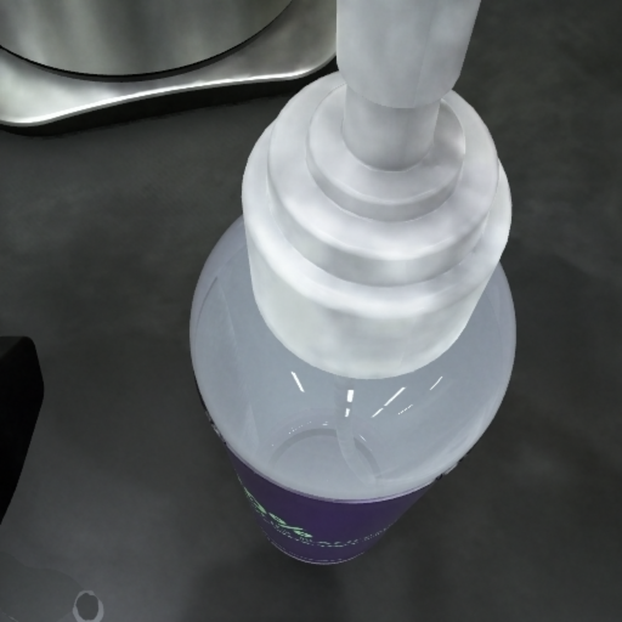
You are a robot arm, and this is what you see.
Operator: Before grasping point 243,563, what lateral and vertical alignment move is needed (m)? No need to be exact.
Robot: 0.03 to the left, 0.12 down
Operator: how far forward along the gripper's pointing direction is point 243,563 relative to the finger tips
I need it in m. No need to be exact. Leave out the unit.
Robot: 0.07
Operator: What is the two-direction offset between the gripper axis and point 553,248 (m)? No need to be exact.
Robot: 0.09 to the right, 0.05 down
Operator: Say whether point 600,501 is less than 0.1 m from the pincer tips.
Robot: no
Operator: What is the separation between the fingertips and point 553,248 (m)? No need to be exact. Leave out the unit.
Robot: 0.19
